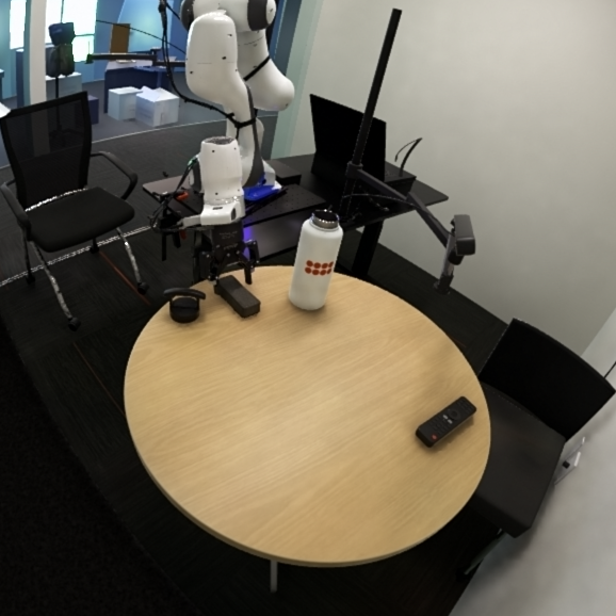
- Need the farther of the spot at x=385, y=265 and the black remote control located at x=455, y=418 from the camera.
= spot at x=385, y=265
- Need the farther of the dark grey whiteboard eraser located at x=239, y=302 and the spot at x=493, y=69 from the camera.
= spot at x=493, y=69
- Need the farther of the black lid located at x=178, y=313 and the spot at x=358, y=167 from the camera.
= spot at x=358, y=167
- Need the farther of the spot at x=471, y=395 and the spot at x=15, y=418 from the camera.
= spot at x=15, y=418
